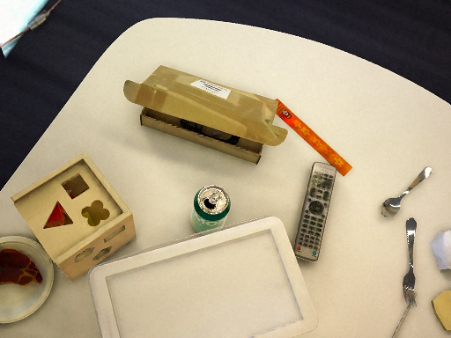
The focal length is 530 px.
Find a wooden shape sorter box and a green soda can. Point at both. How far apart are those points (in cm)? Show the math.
Wooden shape sorter box: at (111, 221), depth ≈ 85.7 cm
Green soda can: at (214, 200), depth ≈ 91.4 cm
Offset in the image plane ≈ 16.9 cm
Depth offset = 91.4 - 85.7 = 5.7 cm
Distance = √(offset in the image plane² + depth offset²) = √(16.9² + 5.7²) = 17.8 cm
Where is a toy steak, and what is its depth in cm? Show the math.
Location: (23, 267)
Opposite edges: (21, 252), (21, 286)
Span in the image = 286 - 252 = 34 px
Physical span ≈ 5.9 cm
Depth = focal length · physical span / span in the image = 530 · 5.9 / 34 = 92.0 cm
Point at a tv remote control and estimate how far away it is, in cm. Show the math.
Location: (321, 191)
Opposite edges: (302, 208), (327, 214)
Span in the image = √((327 - 302)² + (214 - 208)²) = 26 px
Physical span ≈ 5.1 cm
Depth = focal length · physical span / span in the image = 530 · 5.1 / 26 = 104.0 cm
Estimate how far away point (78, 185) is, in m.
0.97
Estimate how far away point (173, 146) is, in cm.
107.6
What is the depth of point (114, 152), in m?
1.06
